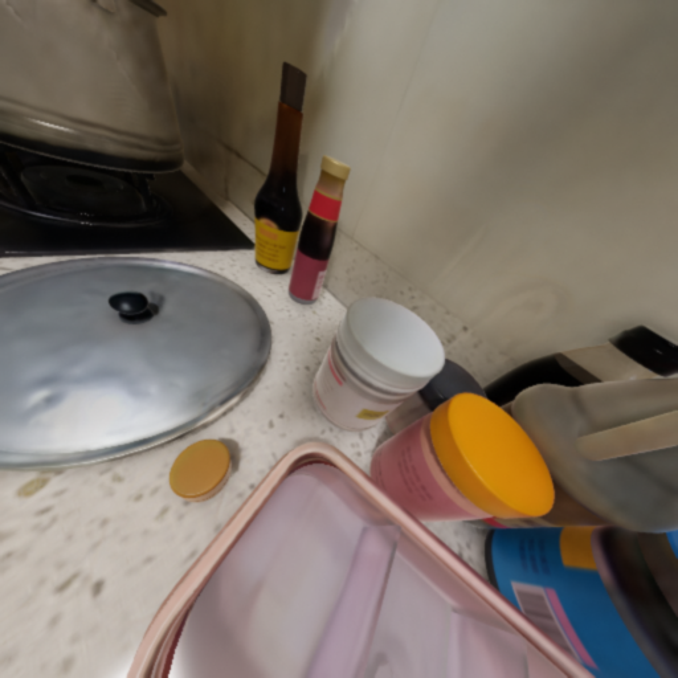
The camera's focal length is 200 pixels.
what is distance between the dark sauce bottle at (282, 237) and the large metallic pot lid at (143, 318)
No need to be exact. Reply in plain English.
Approximately 0.21 m.
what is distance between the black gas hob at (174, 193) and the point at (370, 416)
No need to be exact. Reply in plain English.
Approximately 0.61 m.
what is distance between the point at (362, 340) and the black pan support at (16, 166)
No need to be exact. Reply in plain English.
Approximately 0.58 m.
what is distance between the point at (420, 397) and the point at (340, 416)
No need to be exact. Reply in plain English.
Approximately 0.08 m.
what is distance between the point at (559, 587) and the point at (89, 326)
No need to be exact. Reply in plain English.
Approximately 0.41 m.
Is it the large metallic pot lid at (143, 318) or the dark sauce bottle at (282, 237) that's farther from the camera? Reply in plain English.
The dark sauce bottle is more distant.
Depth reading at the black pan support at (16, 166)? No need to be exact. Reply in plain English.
Around 0.29 m.
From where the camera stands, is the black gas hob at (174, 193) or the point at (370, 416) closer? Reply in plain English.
The point at (370, 416).
